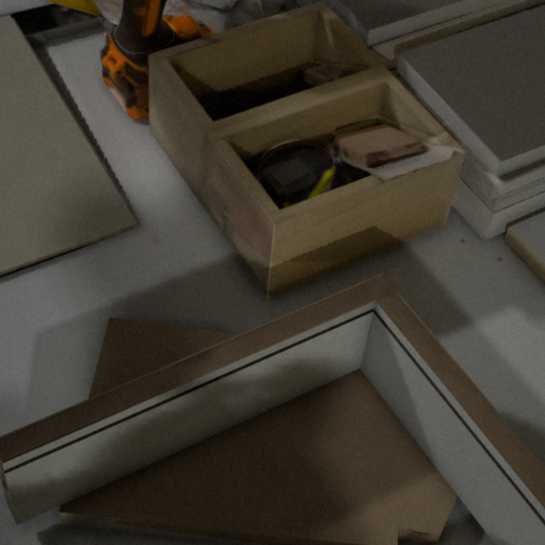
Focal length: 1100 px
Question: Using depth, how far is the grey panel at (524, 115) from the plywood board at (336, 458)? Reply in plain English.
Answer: A string stretched from the grey panel at (524, 115) to the plywood board at (336, 458) would measure 33.8 centimetres.

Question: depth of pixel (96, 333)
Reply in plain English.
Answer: From where the picture was taken, pixel (96, 333) is about 85.8 centimetres away.

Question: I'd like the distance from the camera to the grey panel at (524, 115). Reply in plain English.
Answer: From the lens, the grey panel at (524, 115) is about 92.0 centimetres away.

